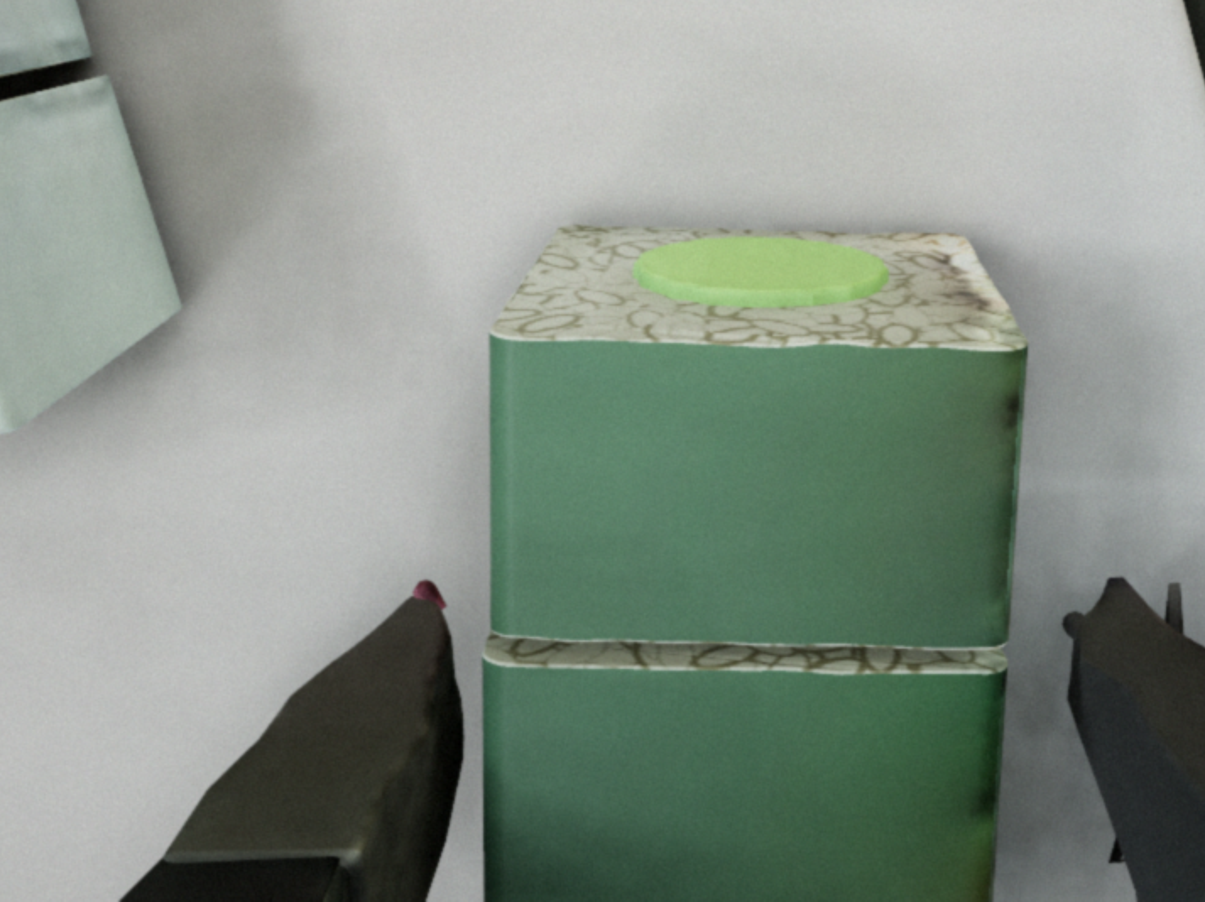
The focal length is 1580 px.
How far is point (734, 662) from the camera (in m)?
0.11
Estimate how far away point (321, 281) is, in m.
0.14
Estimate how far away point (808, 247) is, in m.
0.12
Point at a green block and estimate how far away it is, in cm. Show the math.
Location: (632, 358)
Edge pixels: (490, 431), (1022, 443)
Size in the image = sqrt((1022 - 490)^2 + (443 - 431)^2) = 532 px
Physical size: about 3.5 cm
Depth = focal length * physical size / size in the image = 1580 * 3.5 / 532 = 10.4 cm
